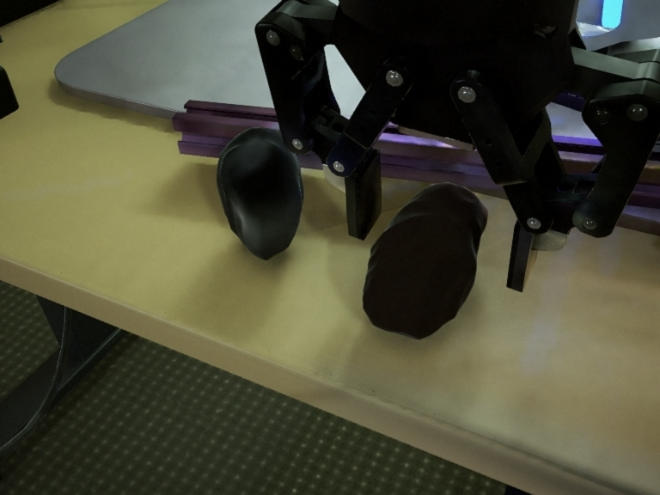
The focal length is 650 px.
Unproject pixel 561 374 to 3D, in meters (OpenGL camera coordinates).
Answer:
(0.097, -0.053, -0.273)

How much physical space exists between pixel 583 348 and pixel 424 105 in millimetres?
134

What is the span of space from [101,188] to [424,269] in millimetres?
226

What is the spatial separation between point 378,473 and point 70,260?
857mm

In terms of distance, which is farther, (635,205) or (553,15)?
(635,205)

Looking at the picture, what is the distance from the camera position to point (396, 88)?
21.8 centimetres

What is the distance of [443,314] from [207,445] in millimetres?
965

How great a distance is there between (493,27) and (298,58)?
0.271 ft

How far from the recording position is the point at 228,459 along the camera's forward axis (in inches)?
44.17

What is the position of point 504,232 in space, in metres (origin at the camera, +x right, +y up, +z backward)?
(0.093, 0.008, -0.347)

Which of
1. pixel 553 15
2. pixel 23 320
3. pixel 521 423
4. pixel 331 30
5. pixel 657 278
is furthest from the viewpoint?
pixel 23 320

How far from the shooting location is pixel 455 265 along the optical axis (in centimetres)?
26.6

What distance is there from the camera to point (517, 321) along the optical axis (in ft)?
0.976

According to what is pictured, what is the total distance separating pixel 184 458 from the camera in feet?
3.698

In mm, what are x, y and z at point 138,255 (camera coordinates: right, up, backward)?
(-101, -4, -345)

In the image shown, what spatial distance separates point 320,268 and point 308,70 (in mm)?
107

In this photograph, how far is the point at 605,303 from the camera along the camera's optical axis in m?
0.304

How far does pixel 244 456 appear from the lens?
1.124 metres

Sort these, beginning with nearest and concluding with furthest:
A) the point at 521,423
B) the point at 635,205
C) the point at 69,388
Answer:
the point at 521,423, the point at 635,205, the point at 69,388

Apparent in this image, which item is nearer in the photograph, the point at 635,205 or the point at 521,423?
the point at 521,423

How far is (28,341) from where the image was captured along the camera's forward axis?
135.4 centimetres

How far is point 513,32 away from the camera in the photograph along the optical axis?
177 mm

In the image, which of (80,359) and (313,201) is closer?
(313,201)
